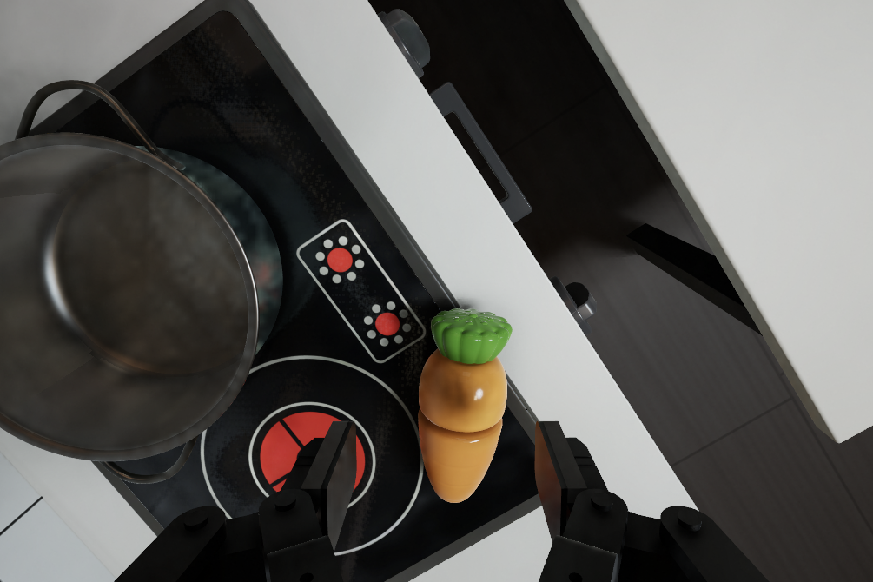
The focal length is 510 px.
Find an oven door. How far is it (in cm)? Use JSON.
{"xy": [445, 94], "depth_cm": 38.3}
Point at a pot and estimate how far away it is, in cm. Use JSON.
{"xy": [57, 332], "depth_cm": 22.6}
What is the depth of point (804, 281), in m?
0.354
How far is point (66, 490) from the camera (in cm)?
25.5
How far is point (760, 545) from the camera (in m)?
0.892
